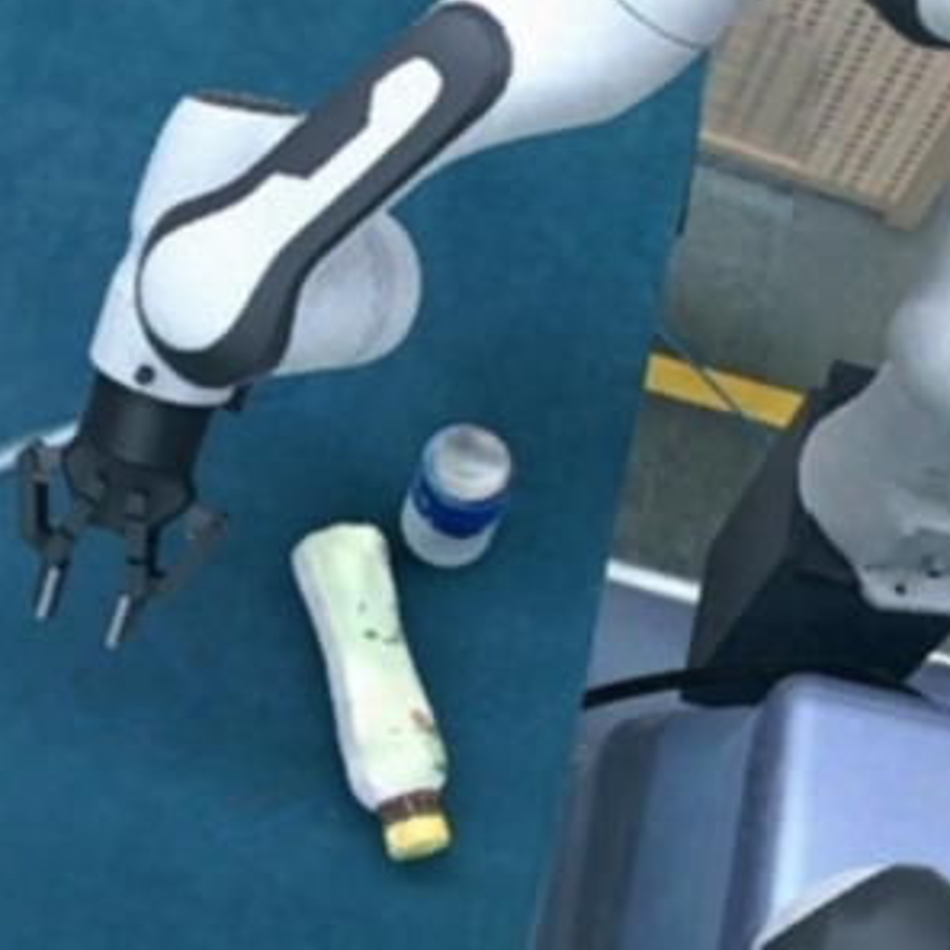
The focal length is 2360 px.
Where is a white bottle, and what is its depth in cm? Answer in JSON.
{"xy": [393, 694], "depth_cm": 153.5}
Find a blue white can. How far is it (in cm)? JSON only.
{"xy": [447, 470], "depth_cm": 156.0}
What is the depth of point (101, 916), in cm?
151.2
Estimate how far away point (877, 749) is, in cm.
158.2
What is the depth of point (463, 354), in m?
1.727
